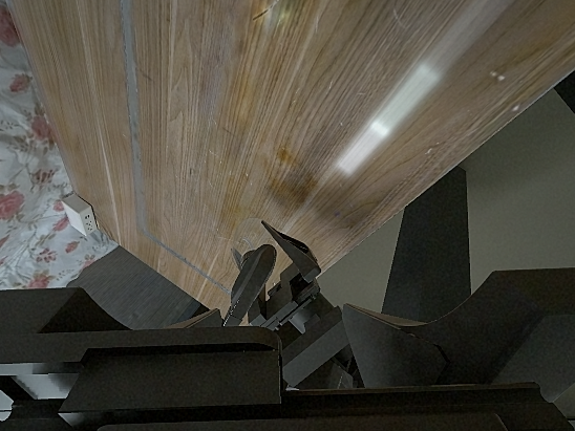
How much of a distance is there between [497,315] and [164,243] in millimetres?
822

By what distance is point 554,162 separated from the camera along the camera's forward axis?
39.66 inches

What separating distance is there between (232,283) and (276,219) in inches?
12.95

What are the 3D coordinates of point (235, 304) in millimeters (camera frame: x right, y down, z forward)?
(-52, 90, 258)

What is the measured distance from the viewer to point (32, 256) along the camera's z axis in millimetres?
799

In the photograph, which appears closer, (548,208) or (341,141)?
(341,141)

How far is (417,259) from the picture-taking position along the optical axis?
0.73 metres

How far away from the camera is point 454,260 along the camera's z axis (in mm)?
748

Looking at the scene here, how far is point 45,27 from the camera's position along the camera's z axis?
0.45 meters

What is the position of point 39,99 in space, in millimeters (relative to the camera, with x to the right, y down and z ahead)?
(-566, -264, 584)

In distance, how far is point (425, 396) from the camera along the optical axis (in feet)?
0.13

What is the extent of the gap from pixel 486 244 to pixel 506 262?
5.26 inches

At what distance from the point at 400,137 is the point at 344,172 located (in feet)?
0.27

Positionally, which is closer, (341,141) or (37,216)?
(341,141)

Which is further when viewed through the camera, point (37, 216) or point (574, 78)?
point (37, 216)

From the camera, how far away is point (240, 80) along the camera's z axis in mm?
359

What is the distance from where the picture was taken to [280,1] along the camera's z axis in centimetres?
28.9
